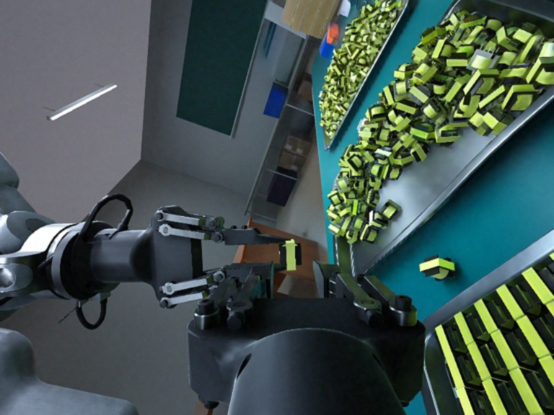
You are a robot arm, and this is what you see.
The three-part move needed to put the fingertips on the component at (385, 210) is 13.0 cm to the right, 2.3 cm up and 16.4 cm forward.
Looking down the gripper's axis, the fingertips are behind the loose component at (400, 86) by 15.9 cm.
The distance from the fingertips to the spot at (473, 84) is 24.5 cm.
